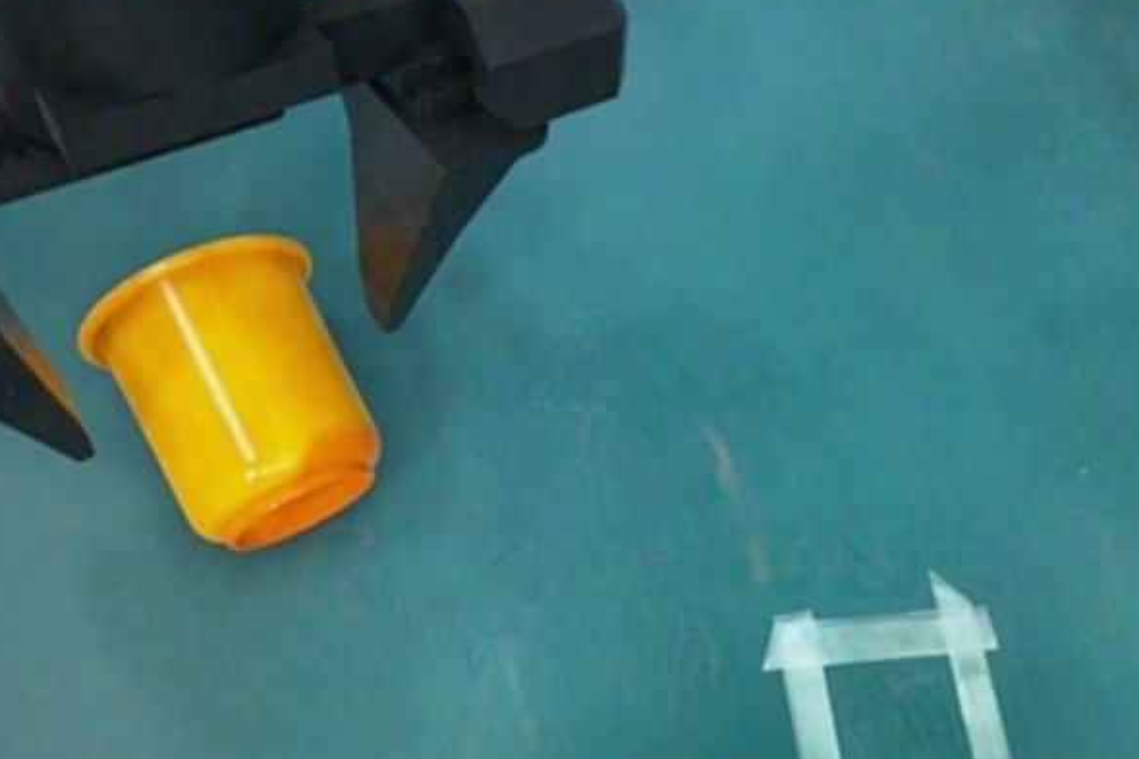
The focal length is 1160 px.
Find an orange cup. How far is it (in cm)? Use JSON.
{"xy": [190, 352], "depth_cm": 27.3}
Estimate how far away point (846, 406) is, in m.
0.380
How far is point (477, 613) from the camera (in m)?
0.312
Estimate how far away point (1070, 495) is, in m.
0.387
